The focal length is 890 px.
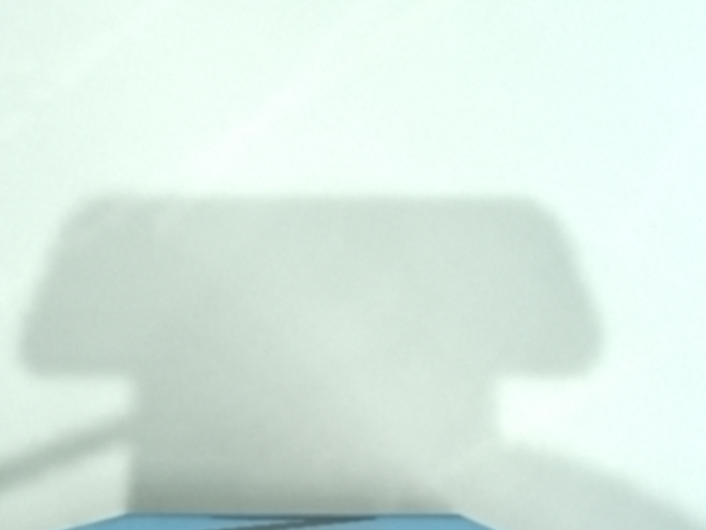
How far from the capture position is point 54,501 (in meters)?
0.126

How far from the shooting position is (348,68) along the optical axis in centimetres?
14.1

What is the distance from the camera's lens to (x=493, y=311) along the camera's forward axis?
133 millimetres

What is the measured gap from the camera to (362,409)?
0.129 meters

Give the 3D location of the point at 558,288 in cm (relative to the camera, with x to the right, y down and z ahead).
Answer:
(3.1, 0.4, 13.4)

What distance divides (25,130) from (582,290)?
0.088 m

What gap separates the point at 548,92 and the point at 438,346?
0.143 ft

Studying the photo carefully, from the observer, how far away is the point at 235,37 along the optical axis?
0.142 meters

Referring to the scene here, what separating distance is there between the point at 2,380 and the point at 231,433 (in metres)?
0.035

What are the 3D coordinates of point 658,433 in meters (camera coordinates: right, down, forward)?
(0.045, 0.025, 0.129)

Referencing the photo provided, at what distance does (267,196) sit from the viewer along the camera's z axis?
0.447 ft

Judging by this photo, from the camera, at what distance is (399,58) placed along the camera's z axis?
14.1cm

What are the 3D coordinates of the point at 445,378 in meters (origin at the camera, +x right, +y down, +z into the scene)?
(0.014, 0.017, 0.131)

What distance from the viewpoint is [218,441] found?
0.128m

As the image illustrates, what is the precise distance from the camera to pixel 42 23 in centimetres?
14.2

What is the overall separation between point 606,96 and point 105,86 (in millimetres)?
78
